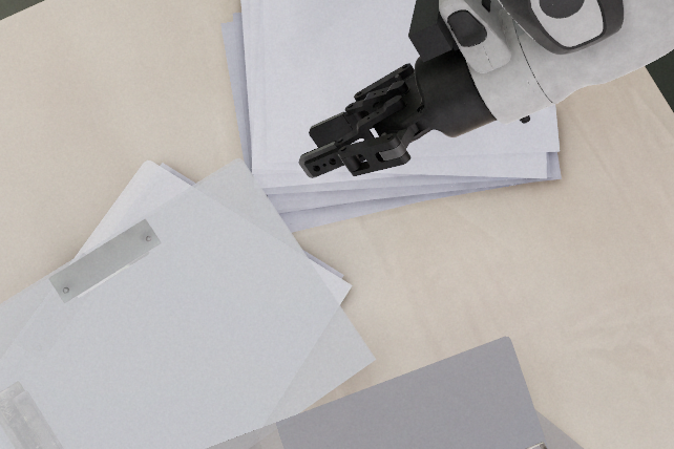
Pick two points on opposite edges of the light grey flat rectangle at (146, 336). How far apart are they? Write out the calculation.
Real size ≈ 21.5 cm
Endpoints: (91, 247), (214, 445)
Apparent size = sqrt((214 - 91)^2 + (445 - 247)^2) = 233 px
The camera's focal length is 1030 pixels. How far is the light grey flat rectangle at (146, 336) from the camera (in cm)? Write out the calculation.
Depth = focal length * real size / apparent size = 1030 * 21.5 / 233 = 95.0 cm
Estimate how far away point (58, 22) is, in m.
1.036
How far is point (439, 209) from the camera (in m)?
1.051
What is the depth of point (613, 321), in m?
1.052
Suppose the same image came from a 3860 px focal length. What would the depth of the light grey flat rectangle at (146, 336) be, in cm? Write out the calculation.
Depth = focal length * real size / apparent size = 3860 * 21.5 / 233 = 356.2 cm
